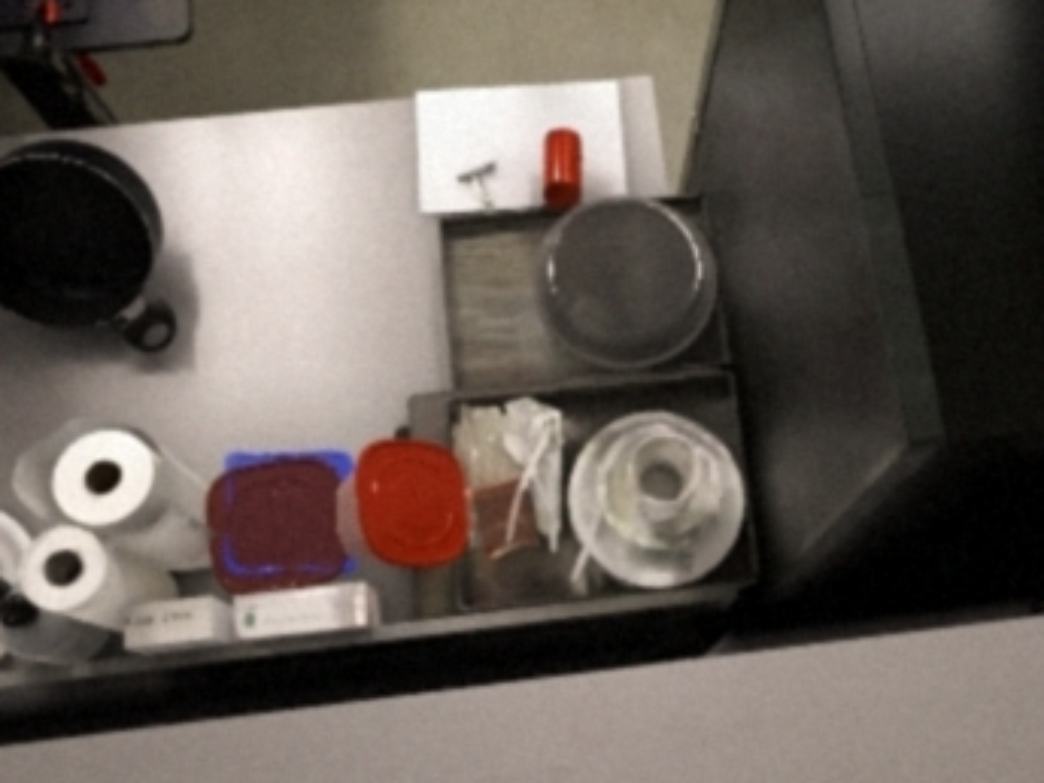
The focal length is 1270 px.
What distance separates the black pot at pixel (x=101, y=241) from the camera? 1.77 meters.
Compute the norm of the vector from the small white box at pixel (x=177, y=626) to the black pot at pixel (x=101, y=241). 0.59 meters.
Check whether the width of the maroon lid at pixel (x=262, y=532) is under 0.3 meters. (Y/N) Y.
please estimate depth for the small white box at pixel (x=177, y=626) 1.48 meters.
Report the depth value at the maroon lid at pixel (x=262, y=532). 1.61 meters.
